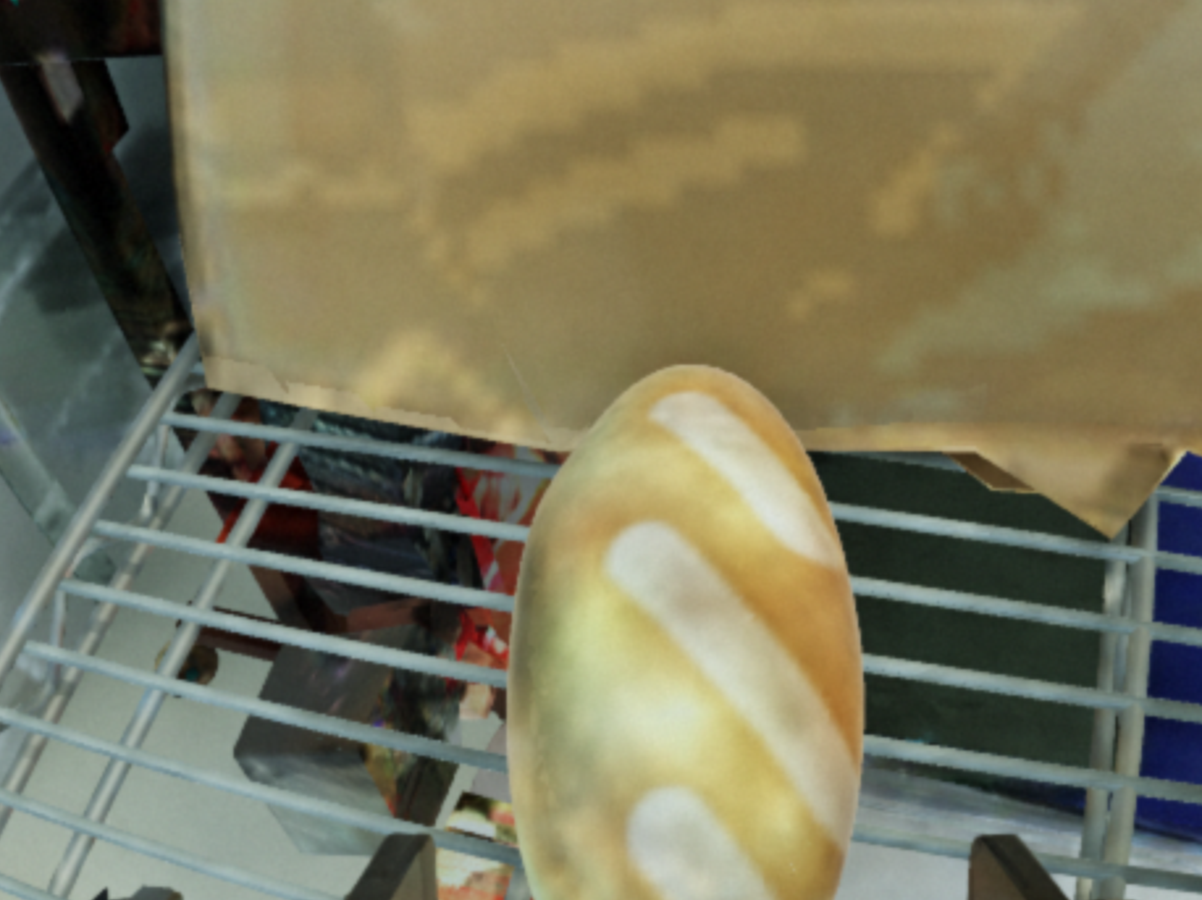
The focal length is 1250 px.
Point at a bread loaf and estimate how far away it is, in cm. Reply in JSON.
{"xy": [665, 754], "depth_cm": 18.9}
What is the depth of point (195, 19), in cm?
28.2
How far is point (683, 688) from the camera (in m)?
0.194
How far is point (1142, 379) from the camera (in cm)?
27.2
